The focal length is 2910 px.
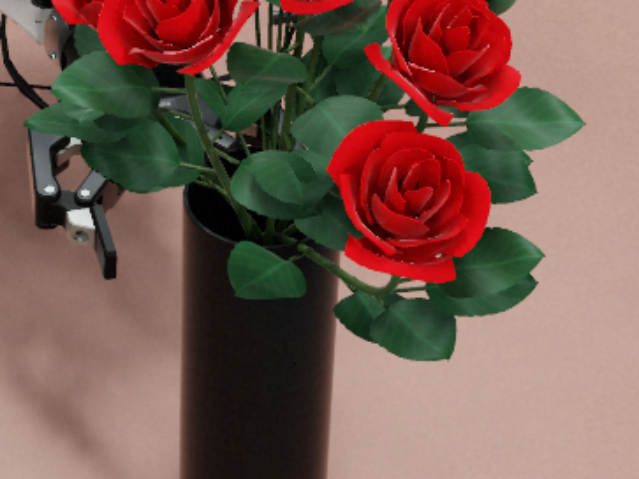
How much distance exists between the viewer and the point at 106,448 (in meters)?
1.58

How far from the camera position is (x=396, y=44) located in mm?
1264

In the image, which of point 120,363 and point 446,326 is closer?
point 446,326

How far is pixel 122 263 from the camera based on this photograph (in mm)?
1698

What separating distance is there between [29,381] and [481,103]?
444mm

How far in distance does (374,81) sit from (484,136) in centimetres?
14.6

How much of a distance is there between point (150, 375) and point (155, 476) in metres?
0.08

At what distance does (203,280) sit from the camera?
141.9 cm

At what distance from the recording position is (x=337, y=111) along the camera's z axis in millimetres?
1313

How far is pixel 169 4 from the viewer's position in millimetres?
1262

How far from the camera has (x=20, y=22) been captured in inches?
64.60

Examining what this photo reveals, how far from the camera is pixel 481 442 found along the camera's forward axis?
62.92 inches

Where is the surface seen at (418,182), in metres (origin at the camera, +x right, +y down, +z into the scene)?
(0.043, -0.025, 1.257)

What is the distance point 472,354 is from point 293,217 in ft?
1.19

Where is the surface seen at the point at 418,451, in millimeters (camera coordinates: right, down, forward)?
(54, 116, 1591)

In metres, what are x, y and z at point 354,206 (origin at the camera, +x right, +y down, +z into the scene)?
(0.015, -0.014, 1.245)

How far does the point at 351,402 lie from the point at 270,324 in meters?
0.21

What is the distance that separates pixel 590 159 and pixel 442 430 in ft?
0.85

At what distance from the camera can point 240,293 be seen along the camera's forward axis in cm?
132.9
